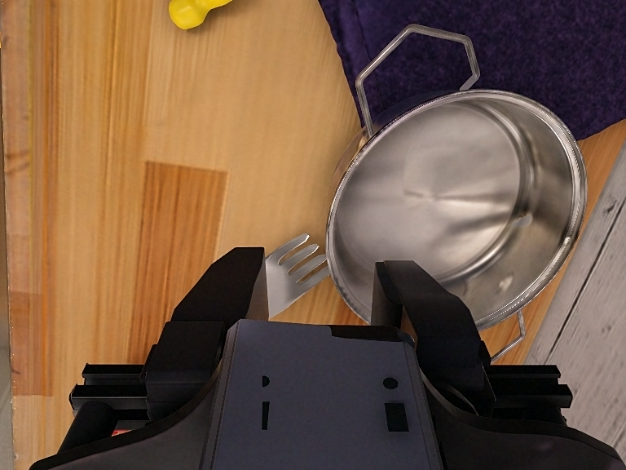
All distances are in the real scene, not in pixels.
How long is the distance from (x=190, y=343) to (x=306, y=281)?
13.3 centimetres

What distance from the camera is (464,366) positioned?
0.100 m

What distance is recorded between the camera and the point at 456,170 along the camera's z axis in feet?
0.725

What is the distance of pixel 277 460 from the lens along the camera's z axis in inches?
2.20

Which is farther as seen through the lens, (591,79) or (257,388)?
(591,79)

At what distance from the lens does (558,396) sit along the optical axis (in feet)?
0.342

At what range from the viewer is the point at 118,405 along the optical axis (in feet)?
0.345

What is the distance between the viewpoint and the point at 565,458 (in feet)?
0.286

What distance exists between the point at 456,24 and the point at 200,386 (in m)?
0.162

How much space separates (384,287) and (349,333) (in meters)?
0.045

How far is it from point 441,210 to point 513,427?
15.1 cm

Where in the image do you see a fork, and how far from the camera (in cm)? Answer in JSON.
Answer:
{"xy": [288, 290], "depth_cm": 23.7}

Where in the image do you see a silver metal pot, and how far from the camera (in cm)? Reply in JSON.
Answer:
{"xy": [438, 165], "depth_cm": 21.8}

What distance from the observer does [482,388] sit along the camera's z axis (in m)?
0.100

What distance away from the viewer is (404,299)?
0.361 feet

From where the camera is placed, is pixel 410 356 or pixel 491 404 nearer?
pixel 410 356

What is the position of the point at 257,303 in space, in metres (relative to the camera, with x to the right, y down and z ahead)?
(-0.014, 0.017, 0.132)

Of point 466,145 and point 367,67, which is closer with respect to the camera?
point 367,67

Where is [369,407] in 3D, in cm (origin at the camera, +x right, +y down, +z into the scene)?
(0.7, 2.1, 6.3)
